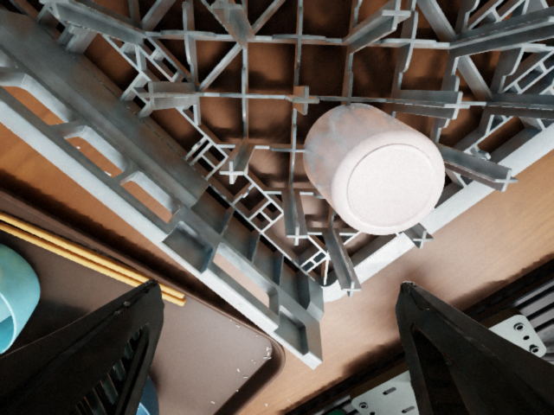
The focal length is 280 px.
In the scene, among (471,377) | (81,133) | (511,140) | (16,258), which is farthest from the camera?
(16,258)

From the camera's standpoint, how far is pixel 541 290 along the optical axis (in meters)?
0.276

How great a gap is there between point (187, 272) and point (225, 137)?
5.63 inches

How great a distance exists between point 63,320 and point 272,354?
0.230 m

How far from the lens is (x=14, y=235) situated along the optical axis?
0.268m

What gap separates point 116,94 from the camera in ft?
0.690

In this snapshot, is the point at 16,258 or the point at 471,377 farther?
the point at 16,258

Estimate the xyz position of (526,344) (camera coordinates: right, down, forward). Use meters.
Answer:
(0.250, 0.138, 0.286)

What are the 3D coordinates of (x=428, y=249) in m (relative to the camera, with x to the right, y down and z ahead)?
(0.149, 0.041, 0.280)

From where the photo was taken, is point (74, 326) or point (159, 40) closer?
point (74, 326)

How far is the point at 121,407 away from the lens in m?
0.075

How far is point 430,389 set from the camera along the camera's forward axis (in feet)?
0.247

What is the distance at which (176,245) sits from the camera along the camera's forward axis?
0.556 feet

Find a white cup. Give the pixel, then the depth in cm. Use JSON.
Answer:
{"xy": [351, 158], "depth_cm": 14.1}

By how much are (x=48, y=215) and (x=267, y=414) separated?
0.347 metres

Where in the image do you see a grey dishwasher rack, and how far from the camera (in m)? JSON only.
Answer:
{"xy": [93, 111], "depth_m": 0.178}

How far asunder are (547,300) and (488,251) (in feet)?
0.246

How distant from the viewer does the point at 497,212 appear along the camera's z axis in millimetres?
266

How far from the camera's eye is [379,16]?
0.421ft
